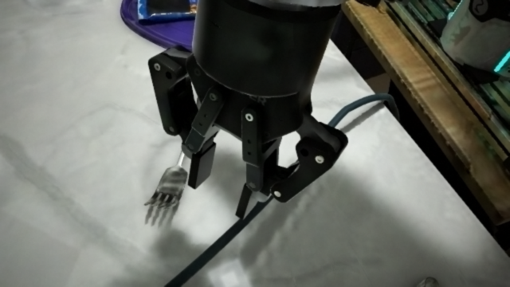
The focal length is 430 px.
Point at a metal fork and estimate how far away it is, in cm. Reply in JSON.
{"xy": [169, 184], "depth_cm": 44.0}
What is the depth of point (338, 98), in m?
0.532
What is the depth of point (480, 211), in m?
0.738
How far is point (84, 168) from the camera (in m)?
0.446
